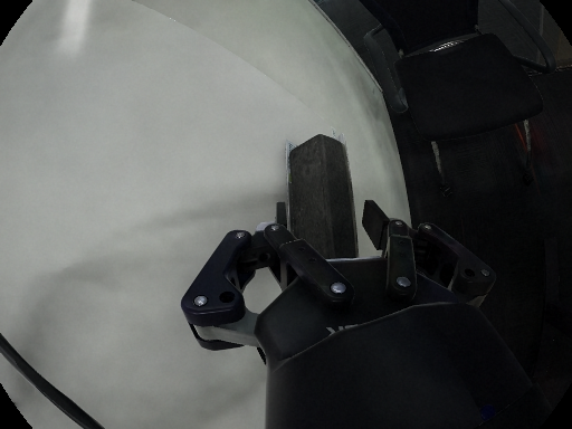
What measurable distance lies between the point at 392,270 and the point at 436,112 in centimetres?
75.2

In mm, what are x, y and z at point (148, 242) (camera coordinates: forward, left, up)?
(118, 82, -17)

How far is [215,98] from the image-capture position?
17.3 cm

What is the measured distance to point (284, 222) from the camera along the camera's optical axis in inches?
5.20

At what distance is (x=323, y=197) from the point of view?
18.8 cm

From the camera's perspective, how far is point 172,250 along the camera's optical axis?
129 mm

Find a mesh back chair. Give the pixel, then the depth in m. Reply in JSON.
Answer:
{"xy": [475, 75], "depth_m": 0.484}

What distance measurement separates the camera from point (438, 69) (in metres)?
0.580

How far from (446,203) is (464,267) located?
1017 millimetres

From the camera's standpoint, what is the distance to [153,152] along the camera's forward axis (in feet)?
0.419

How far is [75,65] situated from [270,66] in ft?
0.941

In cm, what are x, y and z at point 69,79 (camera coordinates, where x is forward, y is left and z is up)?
(8.0, 13.8, 8.6)

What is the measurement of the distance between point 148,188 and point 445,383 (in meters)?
0.155

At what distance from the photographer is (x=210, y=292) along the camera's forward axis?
0.079 meters

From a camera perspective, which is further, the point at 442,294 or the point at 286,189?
the point at 286,189

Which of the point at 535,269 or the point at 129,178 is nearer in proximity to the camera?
the point at 129,178

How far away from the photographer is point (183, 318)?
0.124 metres

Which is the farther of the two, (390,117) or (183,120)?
(390,117)
